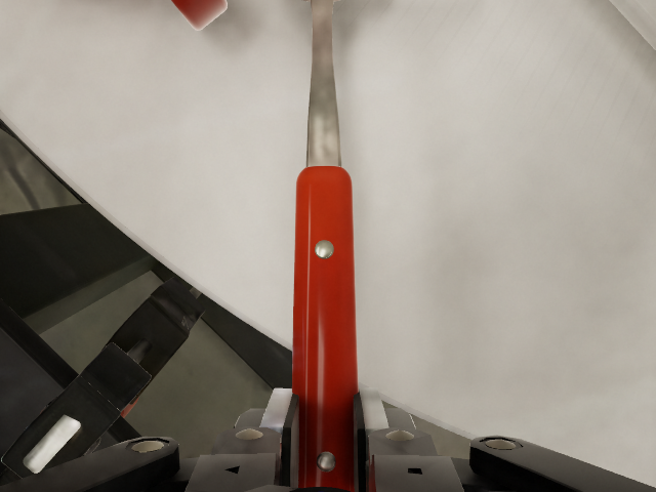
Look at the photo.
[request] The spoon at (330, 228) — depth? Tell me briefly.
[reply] Seen from the camera, the spoon at (330, 228) lies at a depth of 16.6 cm.
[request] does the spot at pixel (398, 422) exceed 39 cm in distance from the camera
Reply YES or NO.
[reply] NO
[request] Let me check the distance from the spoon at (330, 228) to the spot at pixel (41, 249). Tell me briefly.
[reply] The distance of the spoon at (330, 228) from the spot at pixel (41, 249) is about 39.9 cm.
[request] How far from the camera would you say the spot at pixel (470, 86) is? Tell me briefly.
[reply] The range from the camera to the spot at pixel (470, 86) is 22.8 cm.
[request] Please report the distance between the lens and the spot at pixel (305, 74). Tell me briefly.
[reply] The spot at pixel (305, 74) has a depth from the camera of 22.7 cm.
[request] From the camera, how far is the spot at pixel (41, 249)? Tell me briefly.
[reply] The spot at pixel (41, 249) has a depth from the camera of 50.3 cm.
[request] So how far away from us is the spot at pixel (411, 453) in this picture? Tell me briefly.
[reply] The spot at pixel (411, 453) appears at a camera distance of 12.1 cm.
